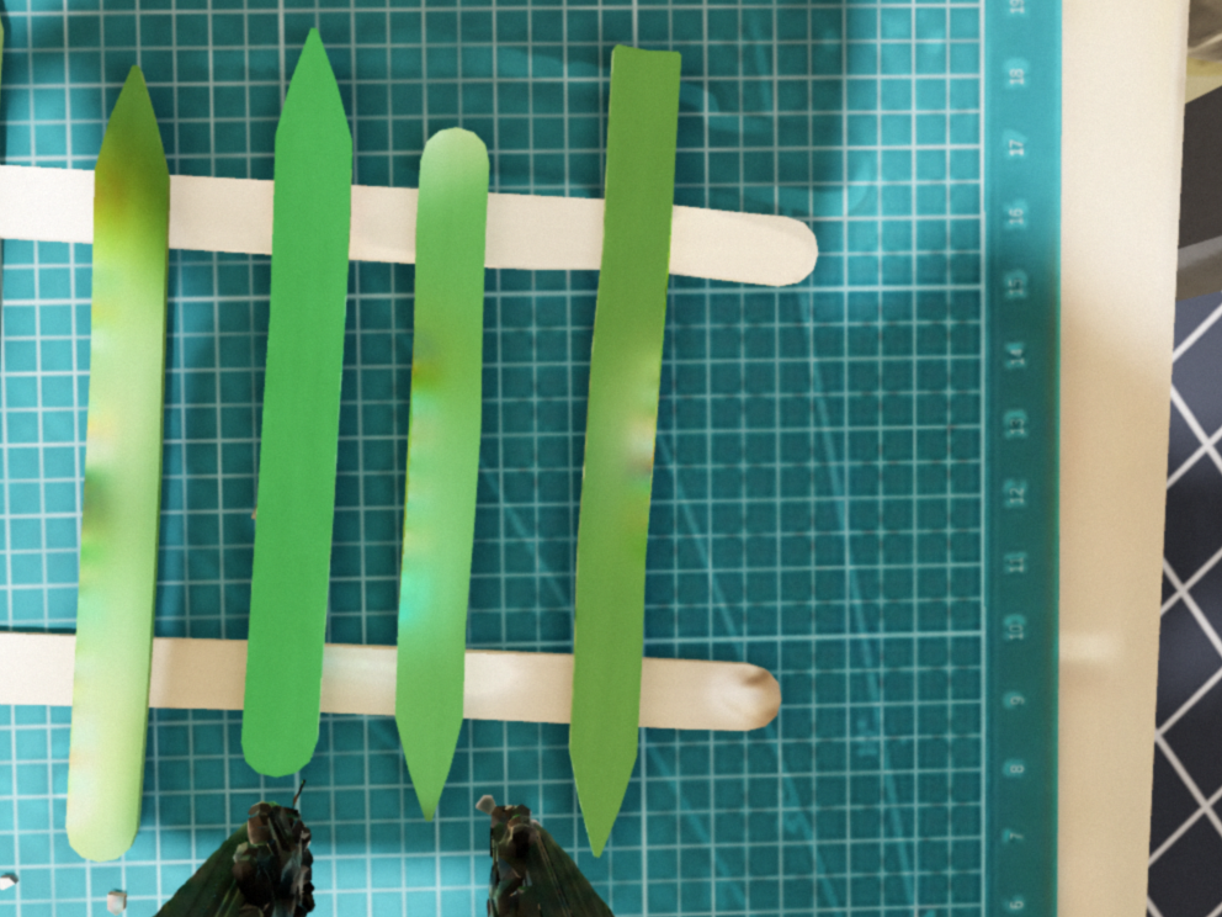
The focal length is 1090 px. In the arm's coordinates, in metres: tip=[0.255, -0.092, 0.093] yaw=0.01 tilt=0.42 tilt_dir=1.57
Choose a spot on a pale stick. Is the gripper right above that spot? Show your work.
Pale stick: pixel (742, 253)
Going straight down, the gripper lands at: (402, 732)
Gap right in the image: about 0.045 m
Gap up in the image: about 0.069 m
Image right, in the arm's axes = (cos(yaw), sin(yaw)) = (cos(0.01), sin(0.01)) = (1.000, 0.010)
Image up, in the arm's axes = (-sin(yaw), cos(yaw)) = (-0.010, 1.000)
Move = gap right * image right + gap up * image up = 0.045 * (1.000, 0.010) + 0.069 * (-0.010, 1.000) = (0.044, 0.069) m
Target = tip + move = (0.255, -0.092) + (0.044, 0.069) = (0.299, -0.023) m
Distance to move = sqrt(0.044^2 + 0.069^2) = 0.082 m
Lined up (within 0.02 m)? 0.082 >= 0.02, so no
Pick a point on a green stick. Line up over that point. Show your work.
Green stick: pixel (303, 388)
Going straight down, the gripper lands at: (402, 732)
Gap right in the image: about -0.016 m
Gap up in the image: about 0.046 m
Image right, in the arm's axes = (cos(yaw), sin(yaw)) = (cos(0.01), sin(0.01)) = (1.000, 0.010)
Image up, in the arm's axes = (-sin(yaw), cos(yaw)) = (-0.010, 1.000)
Move = gap right * image right + gap up * image up = -0.016 * (1.000, 0.010) + 0.046 * (-0.010, 1.000) = (-0.016, 0.046) m
Target = tip + move = (0.255, -0.092) + (-0.016, 0.046) = (0.239, -0.046) m
Distance to move = sqrt((-0.016)^2 + 0.046^2) = 0.049 m
Lined up before moving (within 0.02 m)? 0.049 >= 0.02, so no
